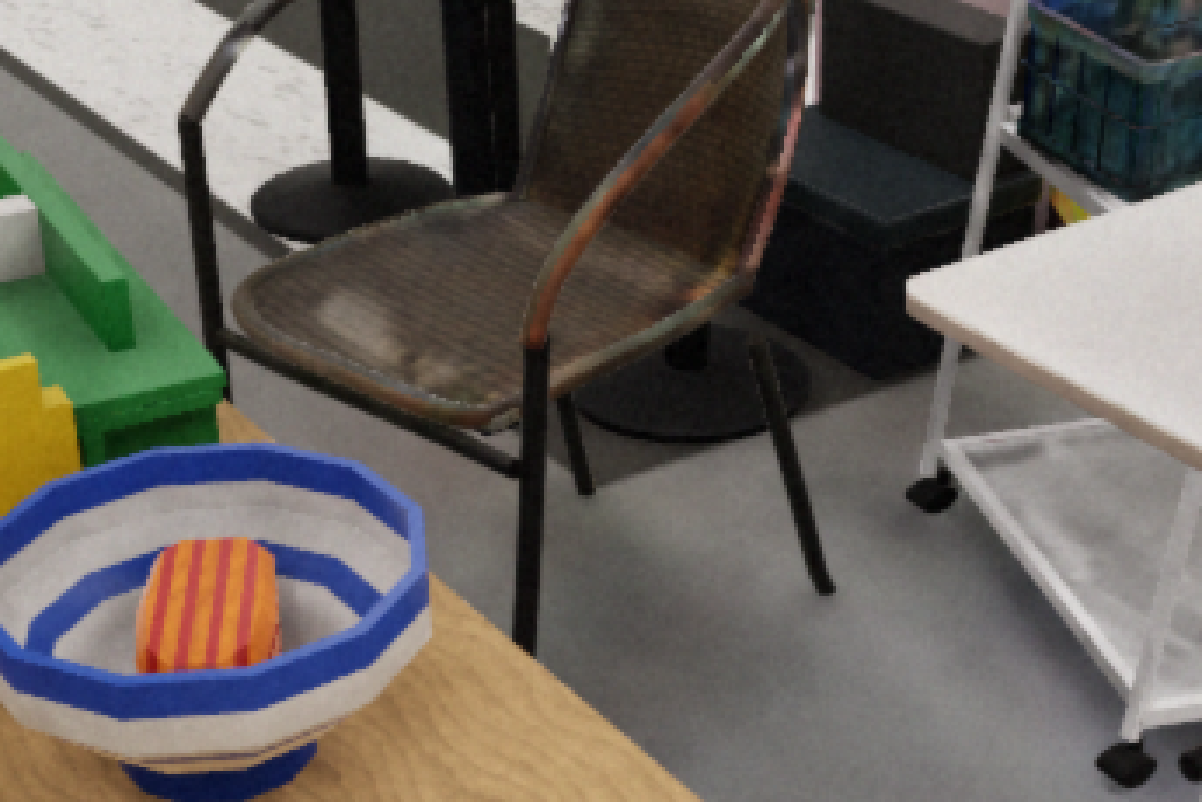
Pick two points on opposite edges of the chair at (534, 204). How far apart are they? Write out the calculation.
Physical size ≈ 51.0 cm
Edges: (233, 27), (718, 313)
Size in pixels = √((718 - 233)² + (313 - 27)²) = 563 px
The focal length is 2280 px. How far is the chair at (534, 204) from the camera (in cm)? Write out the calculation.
Distance = focal length × physical size / size in pixels = 2280 × 51.0 / 563 = 206.5 cm
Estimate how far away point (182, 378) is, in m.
0.662
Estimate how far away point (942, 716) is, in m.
2.167
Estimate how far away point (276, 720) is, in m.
0.538
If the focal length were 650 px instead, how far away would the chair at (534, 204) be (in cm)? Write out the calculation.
Distance = focal length × physical size / size in pixels = 650 × 51.0 / 563 = 58.9 cm
